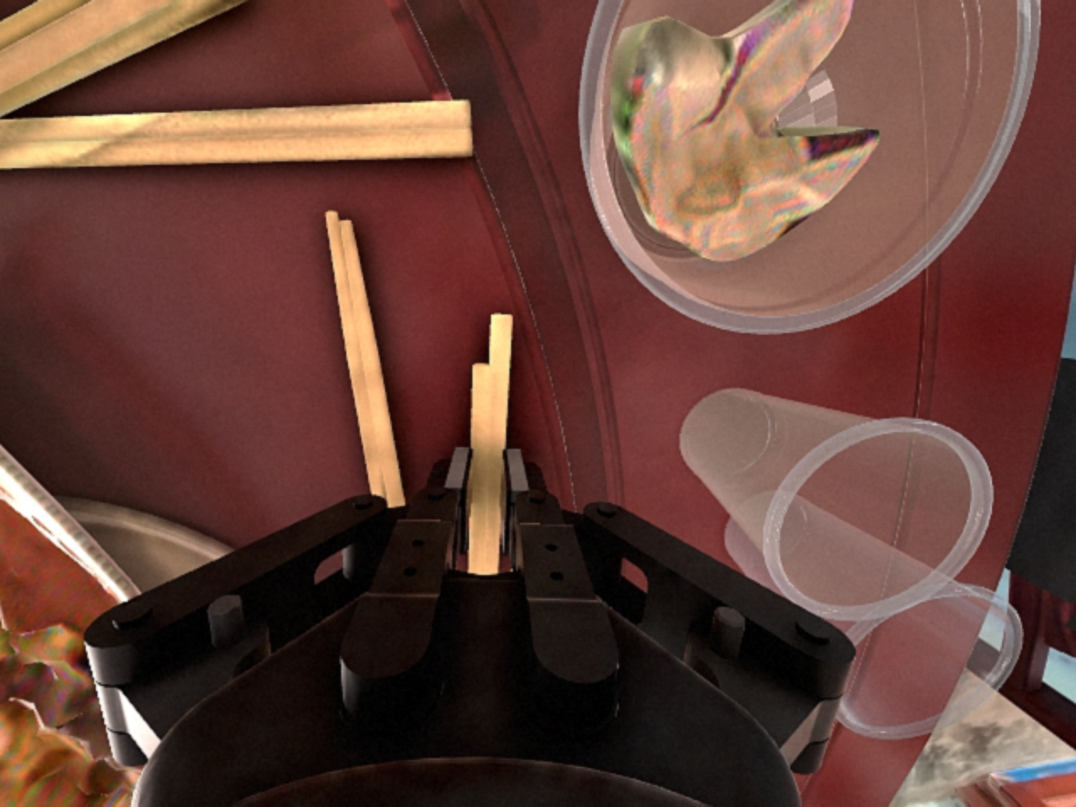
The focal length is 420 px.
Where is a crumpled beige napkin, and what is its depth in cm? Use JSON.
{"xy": [678, 111], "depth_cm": 12.1}
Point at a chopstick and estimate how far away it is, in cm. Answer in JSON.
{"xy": [476, 543], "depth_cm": 16.4}
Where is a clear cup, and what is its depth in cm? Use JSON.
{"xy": [868, 530], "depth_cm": 15.5}
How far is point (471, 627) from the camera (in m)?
0.07
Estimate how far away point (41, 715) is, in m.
0.15
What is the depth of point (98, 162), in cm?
12.8
